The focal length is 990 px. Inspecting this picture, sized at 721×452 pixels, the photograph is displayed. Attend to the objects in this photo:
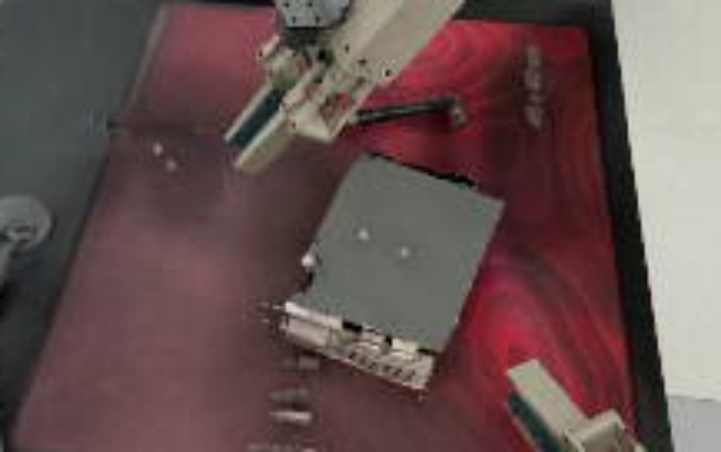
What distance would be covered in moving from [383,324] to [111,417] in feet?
0.62

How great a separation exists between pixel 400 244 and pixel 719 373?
1.01 metres

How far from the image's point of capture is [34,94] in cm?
83.3

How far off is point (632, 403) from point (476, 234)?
15.0 centimetres

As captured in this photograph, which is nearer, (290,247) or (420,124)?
(290,247)

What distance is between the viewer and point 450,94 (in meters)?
0.84

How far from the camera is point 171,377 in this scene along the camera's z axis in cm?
68.0

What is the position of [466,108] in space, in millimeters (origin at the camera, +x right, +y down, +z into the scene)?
(89, -100, 835)

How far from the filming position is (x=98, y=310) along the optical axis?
70.7 cm

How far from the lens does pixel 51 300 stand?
71.4 cm

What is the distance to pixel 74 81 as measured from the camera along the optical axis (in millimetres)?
843

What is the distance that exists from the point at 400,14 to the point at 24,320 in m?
0.35

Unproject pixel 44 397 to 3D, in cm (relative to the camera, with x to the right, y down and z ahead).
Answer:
(-21.2, 11.3, 66.7)

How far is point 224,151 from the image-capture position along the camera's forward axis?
79.8cm

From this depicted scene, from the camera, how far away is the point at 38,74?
847 mm

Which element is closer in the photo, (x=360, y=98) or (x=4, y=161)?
(x=360, y=98)
